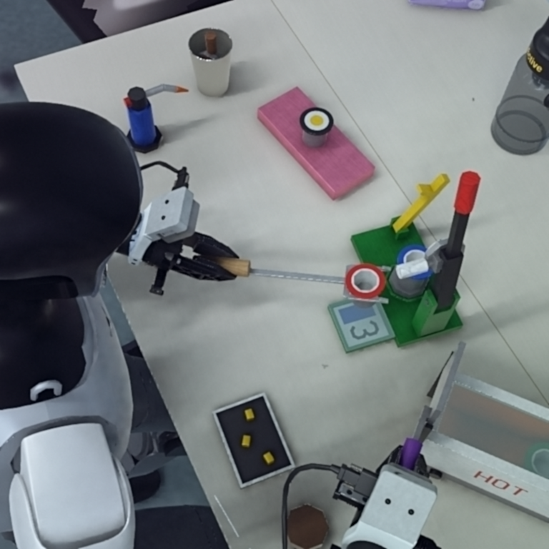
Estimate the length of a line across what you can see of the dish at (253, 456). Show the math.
Physical size ~ 9.3 cm
Edges: (239, 401), (268, 478)
Size in the image = sqrt((268 - 239)**2 + (478 - 401)**2) = 82 px
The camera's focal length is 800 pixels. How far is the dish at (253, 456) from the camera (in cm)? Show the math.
Depth = focal length * physical size / size in the image = 800 * 9.3 / 82 = 90.7 cm
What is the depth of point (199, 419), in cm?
90.5
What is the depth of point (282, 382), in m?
0.930
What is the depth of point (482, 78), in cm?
116.1
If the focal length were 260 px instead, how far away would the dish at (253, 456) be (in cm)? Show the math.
Depth = focal length * physical size / size in the image = 260 * 9.3 / 82 = 29.5 cm
